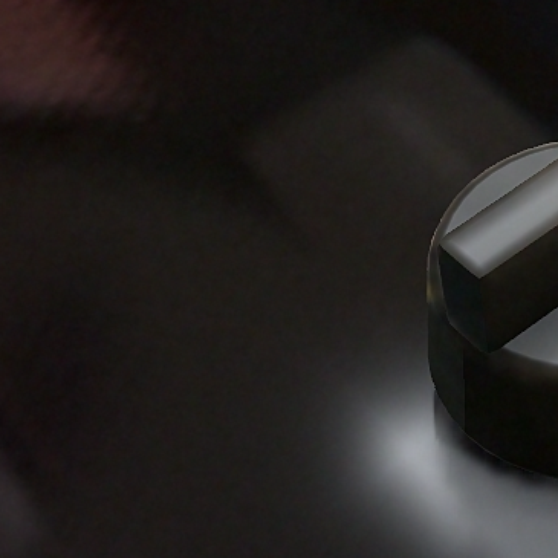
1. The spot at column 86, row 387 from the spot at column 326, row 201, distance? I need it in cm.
About 4.5 cm, straight-line.
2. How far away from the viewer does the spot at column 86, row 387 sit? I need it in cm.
Roughly 24.9 cm.
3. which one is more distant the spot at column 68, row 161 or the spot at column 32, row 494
The spot at column 68, row 161.
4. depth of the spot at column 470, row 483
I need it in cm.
It's roughly 22.8 cm from the lens.
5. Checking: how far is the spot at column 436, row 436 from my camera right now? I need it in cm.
It's about 23.3 cm away.
